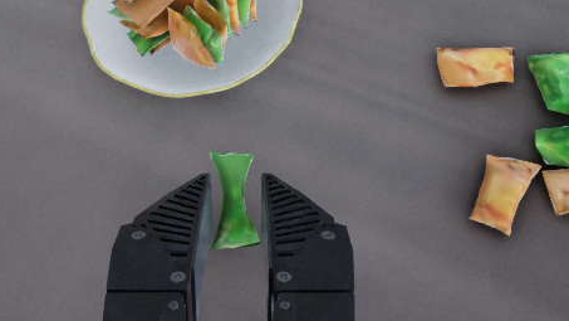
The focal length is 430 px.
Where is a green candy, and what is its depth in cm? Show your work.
Pixel: (243, 230)
Edges: (233, 153), (234, 247)
Span in pixels = √((234 - 233)² + (247 - 153)²) = 94 px
True span ≈ 4.4 cm
Depth = focal length · true span / span in pixels = 430 · 4.4 / 94 = 20.1 cm
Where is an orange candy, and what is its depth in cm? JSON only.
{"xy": [505, 184], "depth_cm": 24.9}
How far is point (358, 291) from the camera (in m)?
0.237
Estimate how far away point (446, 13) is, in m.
0.321
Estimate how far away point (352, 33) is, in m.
0.318
